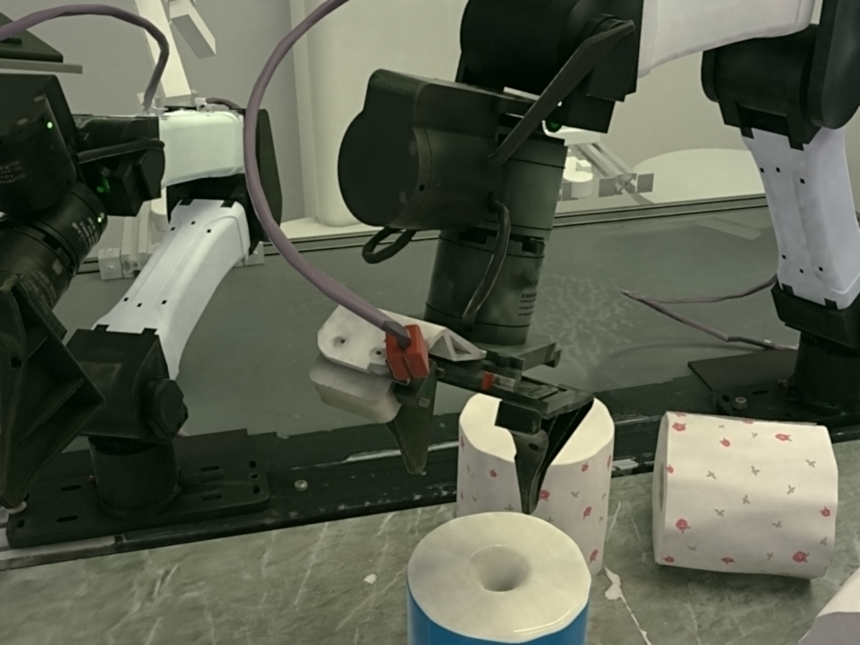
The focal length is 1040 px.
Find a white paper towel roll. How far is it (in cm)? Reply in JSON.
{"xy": [758, 514], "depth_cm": 70.6}
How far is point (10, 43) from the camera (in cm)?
95.8
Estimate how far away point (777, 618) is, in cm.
72.4
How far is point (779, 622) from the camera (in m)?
0.721
